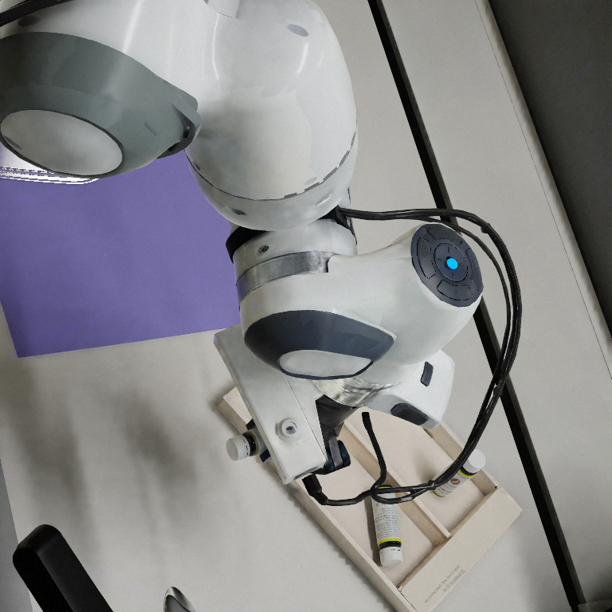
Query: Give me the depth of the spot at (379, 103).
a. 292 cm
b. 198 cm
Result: b
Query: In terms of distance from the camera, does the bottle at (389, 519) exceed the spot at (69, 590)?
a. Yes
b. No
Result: a
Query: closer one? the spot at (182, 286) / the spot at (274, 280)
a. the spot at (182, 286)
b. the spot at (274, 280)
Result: b
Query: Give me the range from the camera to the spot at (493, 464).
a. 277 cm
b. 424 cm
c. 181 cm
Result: c
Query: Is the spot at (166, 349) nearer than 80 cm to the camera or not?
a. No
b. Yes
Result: a
